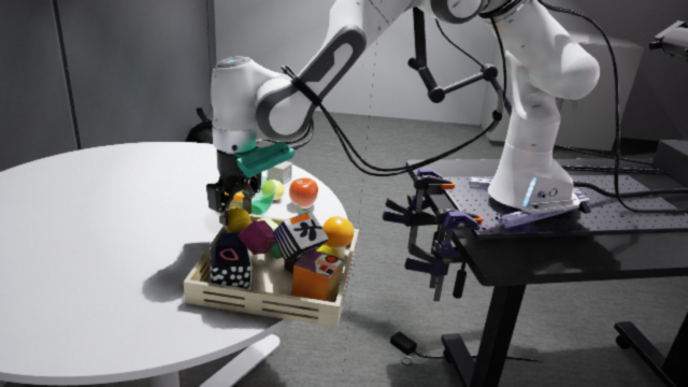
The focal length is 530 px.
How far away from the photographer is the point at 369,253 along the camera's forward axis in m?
2.575

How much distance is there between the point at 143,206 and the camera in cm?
134.8

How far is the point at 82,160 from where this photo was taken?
156.1 centimetres

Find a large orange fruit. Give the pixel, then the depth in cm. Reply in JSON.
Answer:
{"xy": [340, 238], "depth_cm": 115.2}

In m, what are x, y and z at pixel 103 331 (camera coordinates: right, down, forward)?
(-0.428, 0.246, 0.948)

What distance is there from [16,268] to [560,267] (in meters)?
1.139

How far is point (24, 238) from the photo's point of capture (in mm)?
1188

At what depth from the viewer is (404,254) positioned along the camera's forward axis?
258.9 cm

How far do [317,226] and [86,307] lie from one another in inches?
18.37

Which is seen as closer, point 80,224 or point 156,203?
point 80,224

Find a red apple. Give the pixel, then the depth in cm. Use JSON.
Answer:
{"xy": [305, 199], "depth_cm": 136.1}

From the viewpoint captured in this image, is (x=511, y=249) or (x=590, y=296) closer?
(x=511, y=249)

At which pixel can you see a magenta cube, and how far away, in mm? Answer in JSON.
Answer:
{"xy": [259, 231], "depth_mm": 1111}

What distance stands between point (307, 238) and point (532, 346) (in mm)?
1373

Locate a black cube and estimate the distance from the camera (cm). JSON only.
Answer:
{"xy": [237, 267], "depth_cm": 101.4}

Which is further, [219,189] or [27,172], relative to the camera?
[27,172]

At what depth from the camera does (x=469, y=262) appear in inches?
45.86

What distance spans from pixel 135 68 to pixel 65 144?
76.8cm

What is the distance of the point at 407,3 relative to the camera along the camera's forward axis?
1.013 metres

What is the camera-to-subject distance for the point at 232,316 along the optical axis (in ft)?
3.303

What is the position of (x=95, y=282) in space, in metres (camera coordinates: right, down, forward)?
(-0.499, 0.178, 1.069)
